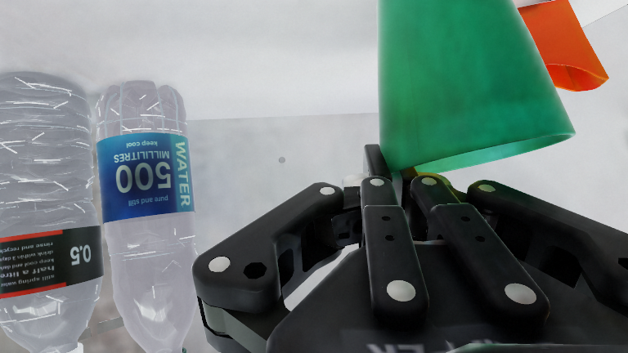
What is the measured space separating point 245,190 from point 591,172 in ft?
1.093

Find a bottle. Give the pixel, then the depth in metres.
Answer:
(155, 242), 0.262 metres

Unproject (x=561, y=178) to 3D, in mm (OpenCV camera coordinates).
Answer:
(233, 2, 342)

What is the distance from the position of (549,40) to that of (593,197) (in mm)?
157

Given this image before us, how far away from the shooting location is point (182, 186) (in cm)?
28.2

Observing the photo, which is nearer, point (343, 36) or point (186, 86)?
point (343, 36)

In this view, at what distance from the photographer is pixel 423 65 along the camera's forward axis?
0.138 metres

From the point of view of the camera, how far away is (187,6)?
20.0 cm

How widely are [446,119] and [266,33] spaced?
156 millimetres

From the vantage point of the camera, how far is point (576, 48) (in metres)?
0.240

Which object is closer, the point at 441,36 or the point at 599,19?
the point at 441,36

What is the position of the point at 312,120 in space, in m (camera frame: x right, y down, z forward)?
(-0.002, -0.070, 0.455)

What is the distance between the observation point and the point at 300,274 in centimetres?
12.1

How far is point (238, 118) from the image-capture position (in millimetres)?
420

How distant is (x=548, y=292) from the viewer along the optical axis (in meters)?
0.087

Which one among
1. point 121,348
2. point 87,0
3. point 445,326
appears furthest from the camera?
point 121,348

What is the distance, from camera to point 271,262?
94 mm

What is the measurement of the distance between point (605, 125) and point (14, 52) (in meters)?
0.433
